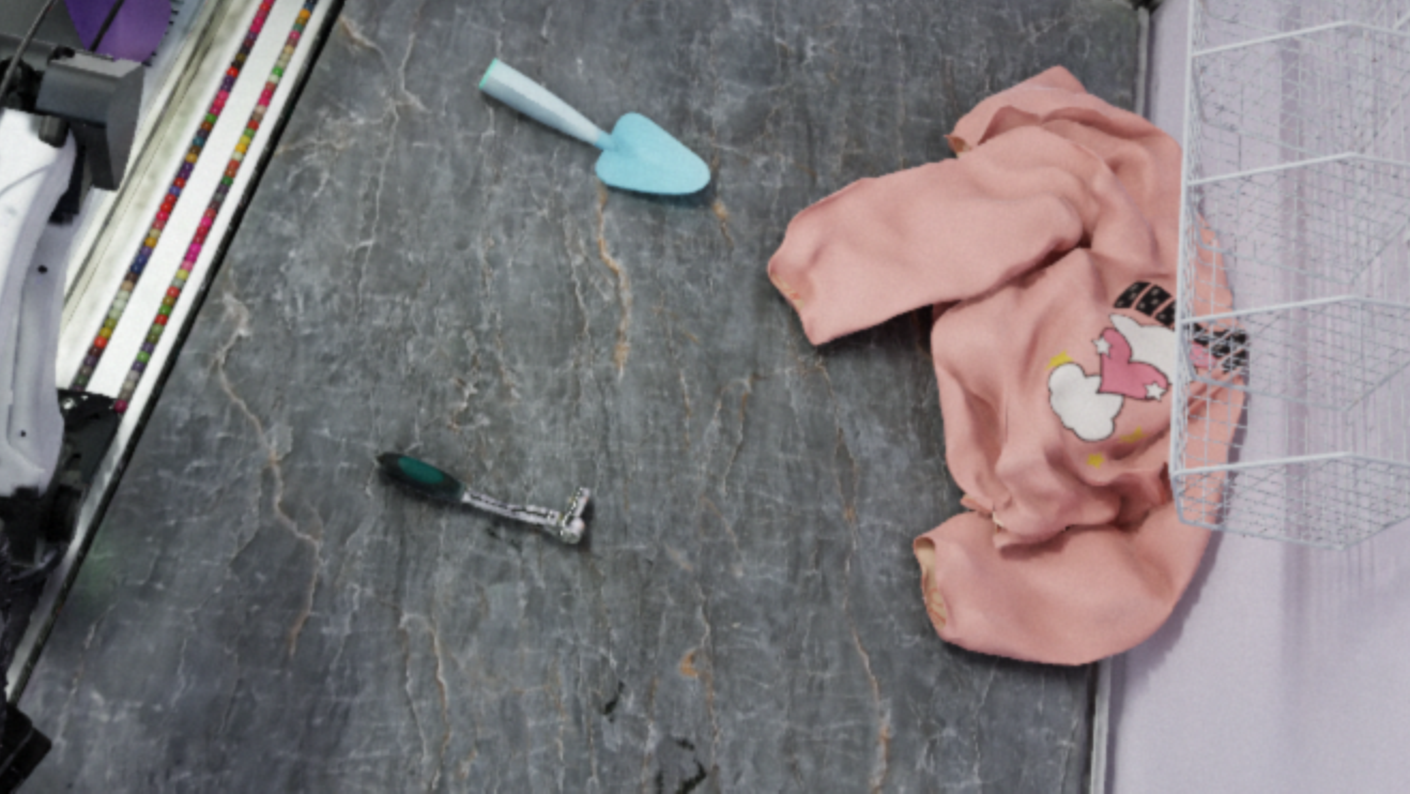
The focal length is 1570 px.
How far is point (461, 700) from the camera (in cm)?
102.5
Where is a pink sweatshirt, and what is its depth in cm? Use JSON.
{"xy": [1043, 255], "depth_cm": 125.0}
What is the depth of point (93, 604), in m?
0.983
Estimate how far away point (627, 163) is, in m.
1.267
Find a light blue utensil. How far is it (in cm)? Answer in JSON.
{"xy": [647, 148], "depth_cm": 127.7}
